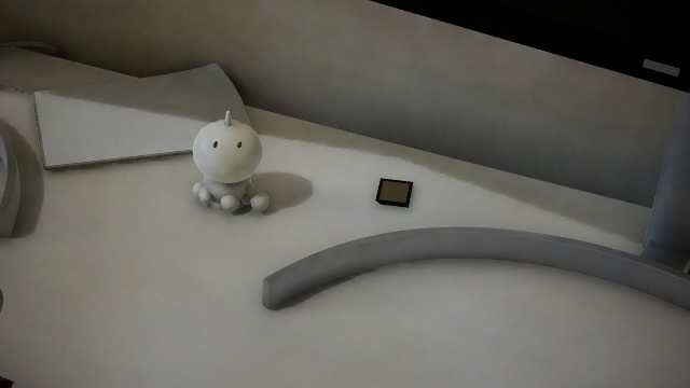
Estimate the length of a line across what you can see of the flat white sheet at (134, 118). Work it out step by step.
Actual span ≈ 16.2 cm
Edges: (39, 134), (243, 101)
Span in the image = √((243 − 39)² + (134 − 101)²) = 207 px
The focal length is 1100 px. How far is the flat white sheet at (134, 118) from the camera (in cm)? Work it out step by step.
Distance = focal length × actual span / span in the image = 1100 × 16.2 / 207 = 86.1 cm
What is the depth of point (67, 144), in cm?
82.2
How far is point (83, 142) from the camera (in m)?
0.826
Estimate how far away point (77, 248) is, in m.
0.728
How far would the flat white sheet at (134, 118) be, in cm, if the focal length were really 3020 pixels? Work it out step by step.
Distance = focal length × actual span / span in the image = 3020 × 16.2 / 207 = 236.3 cm
